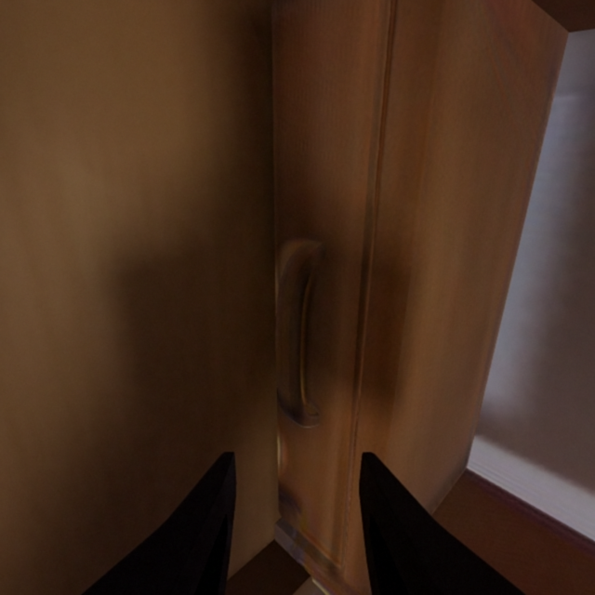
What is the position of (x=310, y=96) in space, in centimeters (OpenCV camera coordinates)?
(0.5, -7.4, 14.6)

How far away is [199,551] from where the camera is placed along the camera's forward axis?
7.0cm

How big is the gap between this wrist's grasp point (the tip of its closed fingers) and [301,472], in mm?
116

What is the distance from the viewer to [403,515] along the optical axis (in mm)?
75

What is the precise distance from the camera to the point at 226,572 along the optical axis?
0.308 ft

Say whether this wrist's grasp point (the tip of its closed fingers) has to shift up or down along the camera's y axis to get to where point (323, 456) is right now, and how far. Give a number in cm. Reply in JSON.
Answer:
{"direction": "down", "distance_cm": 3.2}

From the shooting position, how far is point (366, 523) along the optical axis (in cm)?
9.8

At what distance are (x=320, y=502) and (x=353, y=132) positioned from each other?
179 millimetres

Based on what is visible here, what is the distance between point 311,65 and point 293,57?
10mm

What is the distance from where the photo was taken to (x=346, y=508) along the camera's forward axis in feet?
0.642

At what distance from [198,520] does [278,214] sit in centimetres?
12.8

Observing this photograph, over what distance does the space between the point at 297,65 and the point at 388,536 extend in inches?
5.95

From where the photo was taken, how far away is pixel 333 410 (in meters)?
0.182

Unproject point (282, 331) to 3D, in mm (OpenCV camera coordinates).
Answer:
(-6, 14, 163)

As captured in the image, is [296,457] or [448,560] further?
[296,457]

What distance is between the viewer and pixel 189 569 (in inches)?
2.51

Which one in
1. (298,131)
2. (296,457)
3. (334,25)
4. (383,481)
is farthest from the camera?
(296,457)

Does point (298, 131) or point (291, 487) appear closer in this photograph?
point (298, 131)

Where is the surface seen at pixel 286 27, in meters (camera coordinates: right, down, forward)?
(-0.004, -0.099, 0.146)

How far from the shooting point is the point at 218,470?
0.304 ft

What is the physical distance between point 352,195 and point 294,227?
0.112 feet

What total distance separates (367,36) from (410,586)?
0.469 feet

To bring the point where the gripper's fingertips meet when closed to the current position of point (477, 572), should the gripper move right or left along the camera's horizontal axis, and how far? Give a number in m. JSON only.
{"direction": "right", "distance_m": 0.027}

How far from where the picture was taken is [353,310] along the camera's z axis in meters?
0.158

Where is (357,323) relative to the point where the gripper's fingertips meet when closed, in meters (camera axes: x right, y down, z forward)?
(0.024, -0.037, 0.050)

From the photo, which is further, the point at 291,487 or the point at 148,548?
the point at 291,487

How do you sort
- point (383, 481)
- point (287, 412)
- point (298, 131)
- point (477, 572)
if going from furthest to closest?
1. point (287, 412)
2. point (298, 131)
3. point (383, 481)
4. point (477, 572)
